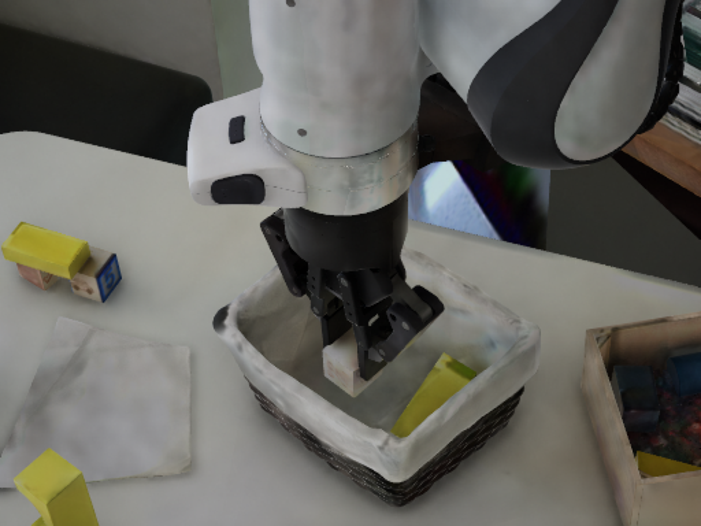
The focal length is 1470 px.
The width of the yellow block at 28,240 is 3 centimeters.
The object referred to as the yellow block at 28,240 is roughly 6 centimeters long.
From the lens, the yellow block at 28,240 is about 112 centimeters away.
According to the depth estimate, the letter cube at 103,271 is 111 centimeters from the camera.
